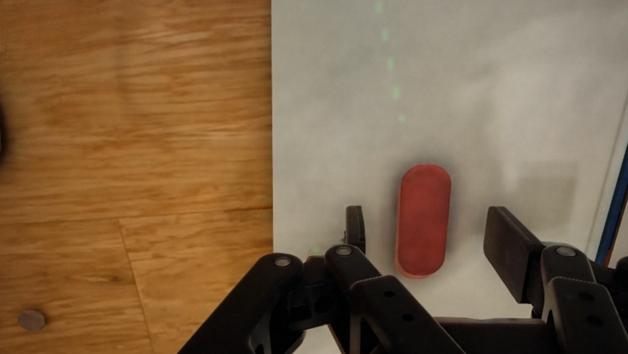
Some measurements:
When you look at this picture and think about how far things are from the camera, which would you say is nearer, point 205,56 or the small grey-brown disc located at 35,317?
point 205,56
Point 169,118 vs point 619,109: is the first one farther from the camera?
yes
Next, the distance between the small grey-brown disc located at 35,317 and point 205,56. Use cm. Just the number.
19.6
